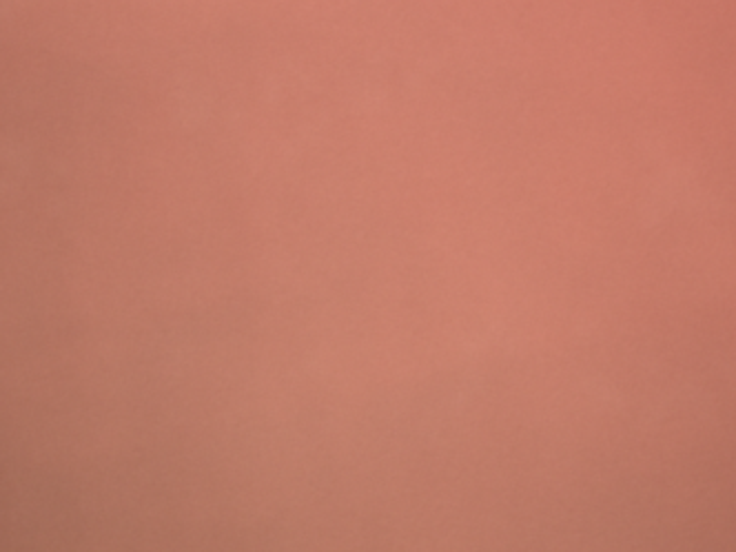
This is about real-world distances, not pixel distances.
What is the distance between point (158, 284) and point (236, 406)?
1.8cm

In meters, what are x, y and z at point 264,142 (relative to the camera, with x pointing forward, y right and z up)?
(0.190, -0.014, 0.018)

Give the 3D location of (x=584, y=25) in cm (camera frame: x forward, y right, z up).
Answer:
(19.9, 2.9, 3.4)

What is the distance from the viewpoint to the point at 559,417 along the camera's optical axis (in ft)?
0.615

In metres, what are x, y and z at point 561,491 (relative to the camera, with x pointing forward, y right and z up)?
(0.186, 0.024, -0.026)

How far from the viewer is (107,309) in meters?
0.182

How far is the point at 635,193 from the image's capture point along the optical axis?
19.5 centimetres

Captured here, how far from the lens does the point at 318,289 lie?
0.186 metres

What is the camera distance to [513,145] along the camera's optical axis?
0.194m

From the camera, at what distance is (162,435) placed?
180 millimetres

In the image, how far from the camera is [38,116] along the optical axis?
0.610ft

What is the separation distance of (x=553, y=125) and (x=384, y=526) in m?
0.058

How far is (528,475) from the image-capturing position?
0.185 metres

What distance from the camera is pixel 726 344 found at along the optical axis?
0.632 ft
